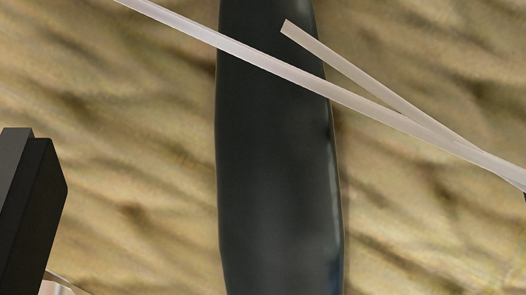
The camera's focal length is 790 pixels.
Operator: Can you confirm the jaws are lined up with pixel column 424, row 100 to within 3 centimeters?
Robot: no
Operator: Would the gripper still be short of pixel column 468, row 257 after advancing 7 centimeters in the direction it points?
Robot: no
Operator: Pixel column 468, row 257 - right of the hand or not?
Robot: yes
Operator: Relative to the TCP, is pixel column 200, row 202 off to the right?
Robot: no
